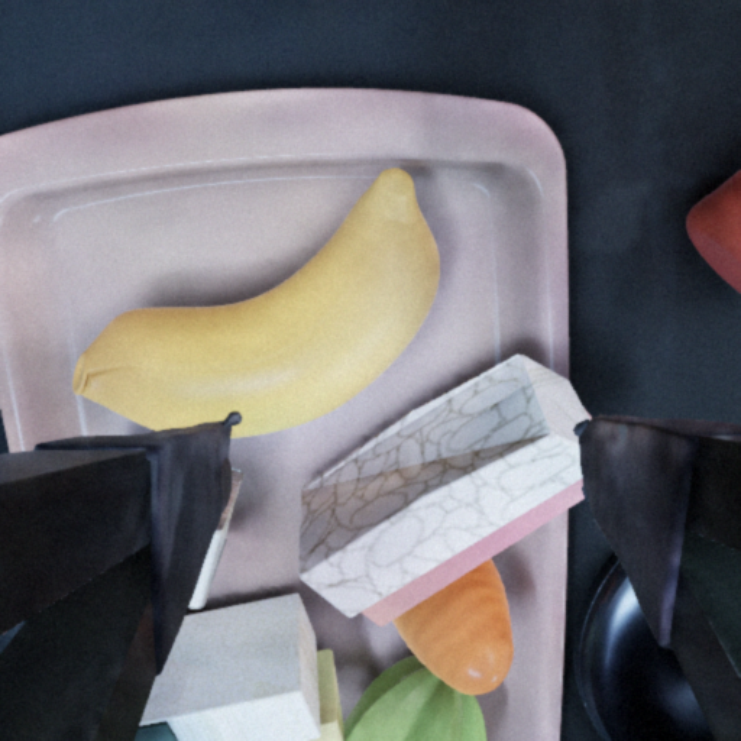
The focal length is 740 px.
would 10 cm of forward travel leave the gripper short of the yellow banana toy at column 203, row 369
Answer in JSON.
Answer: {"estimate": false}
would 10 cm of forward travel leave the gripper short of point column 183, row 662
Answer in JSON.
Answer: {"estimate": false}
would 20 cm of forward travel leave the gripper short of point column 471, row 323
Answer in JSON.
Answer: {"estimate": false}
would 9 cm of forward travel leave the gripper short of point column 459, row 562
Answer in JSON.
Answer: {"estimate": false}
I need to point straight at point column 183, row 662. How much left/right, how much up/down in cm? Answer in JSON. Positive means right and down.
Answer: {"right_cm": -5.6, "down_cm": 10.2}
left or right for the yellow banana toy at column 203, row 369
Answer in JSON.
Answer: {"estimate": "left"}
